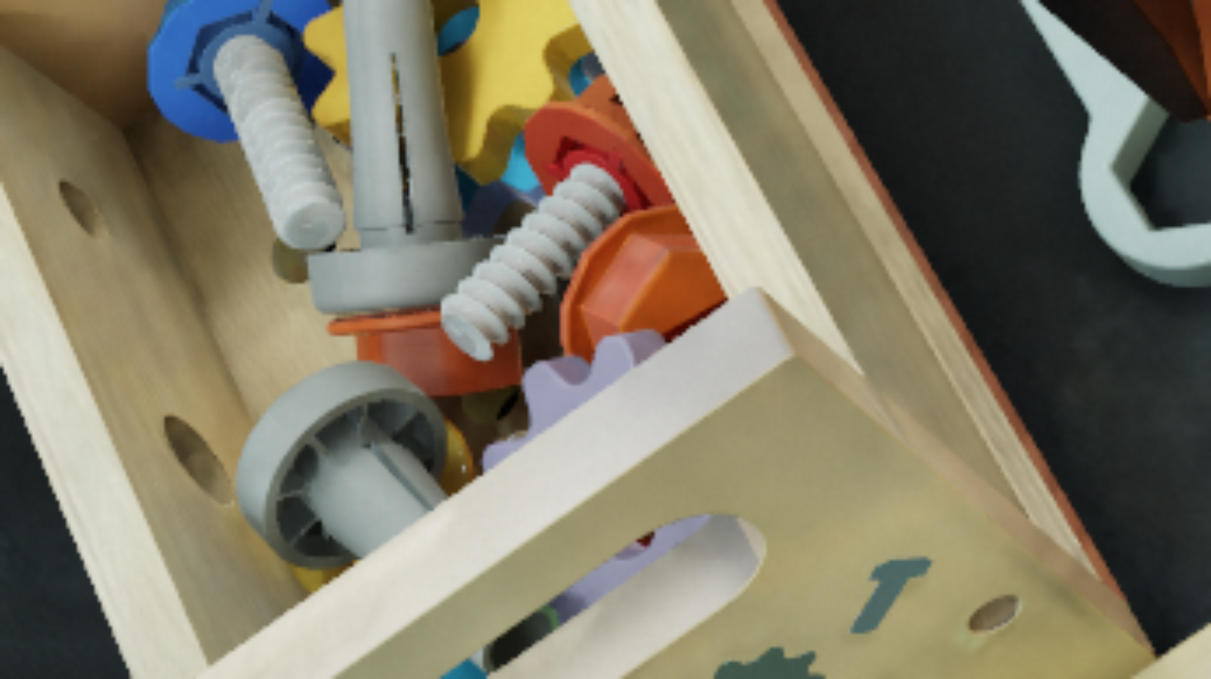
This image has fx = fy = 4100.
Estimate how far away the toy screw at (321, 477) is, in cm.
61.8
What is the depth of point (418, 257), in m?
0.65
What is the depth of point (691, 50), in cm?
61.1
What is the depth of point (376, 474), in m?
0.62
